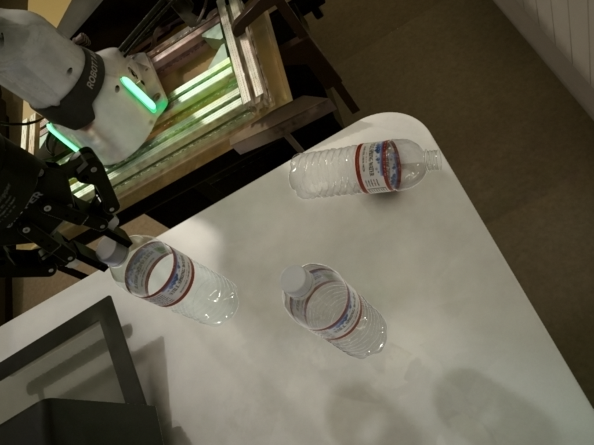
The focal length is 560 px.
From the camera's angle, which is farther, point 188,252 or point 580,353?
point 580,353

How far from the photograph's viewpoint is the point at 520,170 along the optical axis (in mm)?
1454

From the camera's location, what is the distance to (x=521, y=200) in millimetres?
1420

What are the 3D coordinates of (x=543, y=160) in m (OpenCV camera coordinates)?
(0.629, -0.159, 1.439)

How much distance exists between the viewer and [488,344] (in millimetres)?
593

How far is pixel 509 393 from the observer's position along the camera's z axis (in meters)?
0.565

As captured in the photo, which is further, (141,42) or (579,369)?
(579,369)

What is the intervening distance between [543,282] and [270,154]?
76.4cm

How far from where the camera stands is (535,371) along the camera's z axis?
0.563 meters

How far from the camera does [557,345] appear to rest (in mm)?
1247

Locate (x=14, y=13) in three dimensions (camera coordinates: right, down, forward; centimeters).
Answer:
(-37.9, -28.2, 75.8)

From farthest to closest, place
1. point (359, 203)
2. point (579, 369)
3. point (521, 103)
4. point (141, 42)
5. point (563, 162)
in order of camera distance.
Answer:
1. point (521, 103)
2. point (563, 162)
3. point (579, 369)
4. point (141, 42)
5. point (359, 203)

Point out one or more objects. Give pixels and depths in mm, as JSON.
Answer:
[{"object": "water bottle", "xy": [164, 263], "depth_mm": 564}]

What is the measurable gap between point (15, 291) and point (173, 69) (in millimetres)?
1521

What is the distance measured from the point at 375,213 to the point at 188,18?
0.500 m

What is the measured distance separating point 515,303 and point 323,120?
3.245ft

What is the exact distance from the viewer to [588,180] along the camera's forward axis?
136.7 centimetres

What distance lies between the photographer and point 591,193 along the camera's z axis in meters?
1.351
